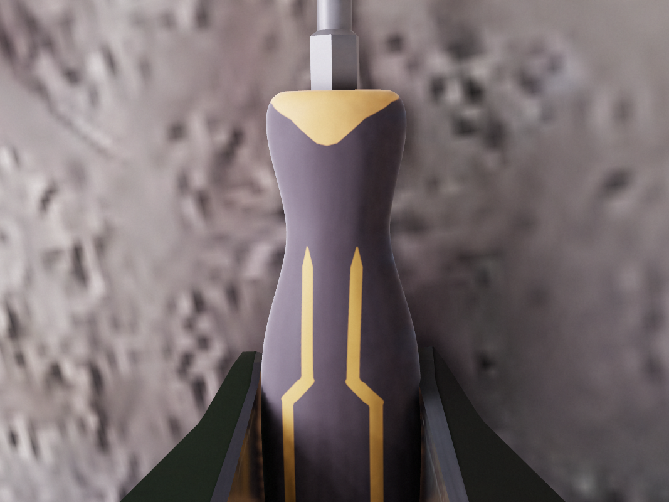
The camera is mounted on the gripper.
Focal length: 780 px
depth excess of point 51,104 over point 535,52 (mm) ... 32
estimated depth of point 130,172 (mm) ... 177
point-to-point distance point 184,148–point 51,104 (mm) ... 34
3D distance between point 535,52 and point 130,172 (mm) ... 92
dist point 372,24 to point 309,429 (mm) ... 79
